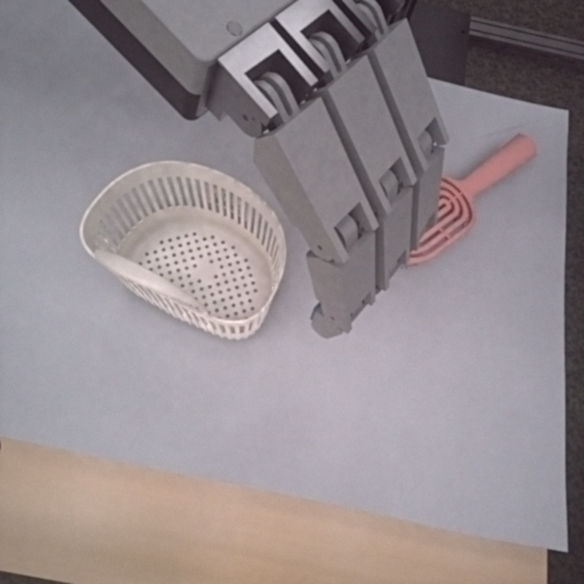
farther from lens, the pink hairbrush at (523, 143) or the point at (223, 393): the pink hairbrush at (523, 143)
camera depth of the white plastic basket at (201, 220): 44 cm
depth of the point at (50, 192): 44 cm
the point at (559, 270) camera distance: 48 cm
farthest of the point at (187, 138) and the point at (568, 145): the point at (568, 145)
